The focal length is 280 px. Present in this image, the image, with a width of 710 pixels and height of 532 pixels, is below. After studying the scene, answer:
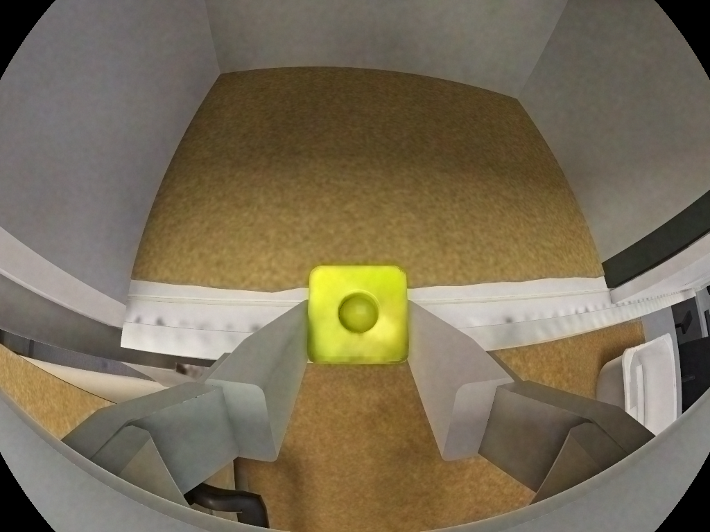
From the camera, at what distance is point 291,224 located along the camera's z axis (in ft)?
0.677

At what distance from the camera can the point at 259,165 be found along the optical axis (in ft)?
0.749

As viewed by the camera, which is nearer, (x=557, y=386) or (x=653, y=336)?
(x=557, y=386)

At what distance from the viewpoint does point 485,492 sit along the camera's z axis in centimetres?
31.9

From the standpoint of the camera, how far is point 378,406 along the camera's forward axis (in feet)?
1.241

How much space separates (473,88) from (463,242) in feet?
0.962

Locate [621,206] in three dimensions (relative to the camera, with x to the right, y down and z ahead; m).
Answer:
(0.283, -0.063, 0.191)

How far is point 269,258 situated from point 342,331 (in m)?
0.123

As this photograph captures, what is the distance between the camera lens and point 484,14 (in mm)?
224

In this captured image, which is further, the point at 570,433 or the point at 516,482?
the point at 516,482

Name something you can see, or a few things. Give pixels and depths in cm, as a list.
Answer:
- yellow block [376,296]: 9.2 cm

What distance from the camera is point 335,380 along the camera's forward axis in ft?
1.280

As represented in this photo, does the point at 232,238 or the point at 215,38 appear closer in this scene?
the point at 232,238

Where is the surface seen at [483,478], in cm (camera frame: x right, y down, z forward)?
(21.5, 35.6, 33.1)

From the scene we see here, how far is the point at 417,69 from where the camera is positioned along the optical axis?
32.0 centimetres

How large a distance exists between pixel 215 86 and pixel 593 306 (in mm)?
522

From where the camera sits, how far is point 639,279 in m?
0.171

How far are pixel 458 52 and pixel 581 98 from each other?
0.585 feet
